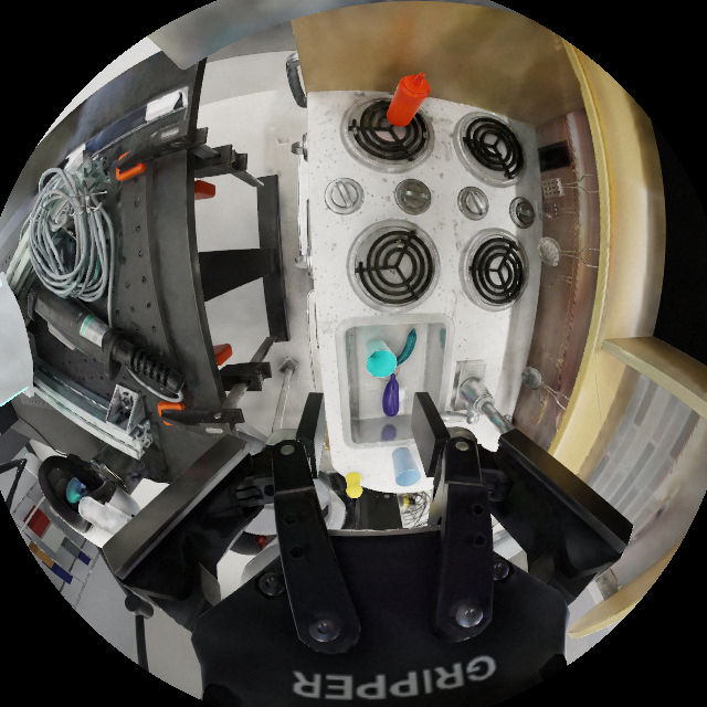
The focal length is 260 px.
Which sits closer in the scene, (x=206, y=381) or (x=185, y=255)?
(x=185, y=255)

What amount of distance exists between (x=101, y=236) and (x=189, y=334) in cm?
13.7

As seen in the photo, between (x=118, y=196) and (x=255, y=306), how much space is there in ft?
2.53

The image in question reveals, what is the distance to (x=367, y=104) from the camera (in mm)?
245

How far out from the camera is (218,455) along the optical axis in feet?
0.22

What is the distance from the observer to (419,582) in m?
0.04

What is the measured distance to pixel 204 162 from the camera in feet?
0.61

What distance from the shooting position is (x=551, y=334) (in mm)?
351

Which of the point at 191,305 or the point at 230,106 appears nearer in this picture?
the point at 191,305

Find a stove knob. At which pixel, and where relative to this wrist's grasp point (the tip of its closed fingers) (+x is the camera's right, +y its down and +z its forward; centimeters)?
[345,196], offset (-1.8, -22.4, 16.2)

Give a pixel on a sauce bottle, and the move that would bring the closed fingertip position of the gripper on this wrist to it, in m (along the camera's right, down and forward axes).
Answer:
(420, 90), offset (0.062, -0.298, 0.039)

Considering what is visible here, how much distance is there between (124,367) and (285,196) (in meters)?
0.78

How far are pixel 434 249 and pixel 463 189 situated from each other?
0.11 meters

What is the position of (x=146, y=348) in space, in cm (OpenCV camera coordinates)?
(-21.3, -0.5, 21.0)

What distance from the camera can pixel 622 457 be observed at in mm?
176

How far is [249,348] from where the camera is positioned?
96.8 cm

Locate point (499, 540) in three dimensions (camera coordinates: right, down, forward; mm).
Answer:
(874, 1118, 1102)

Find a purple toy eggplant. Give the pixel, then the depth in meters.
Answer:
(392,408), 0.482 meters

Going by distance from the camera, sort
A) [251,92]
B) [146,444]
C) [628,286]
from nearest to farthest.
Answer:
[628,286] → [146,444] → [251,92]

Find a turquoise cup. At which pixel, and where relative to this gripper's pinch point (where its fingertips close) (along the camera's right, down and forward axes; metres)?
[376, 357], offset (0.033, -0.018, 0.343)

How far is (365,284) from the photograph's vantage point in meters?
0.34
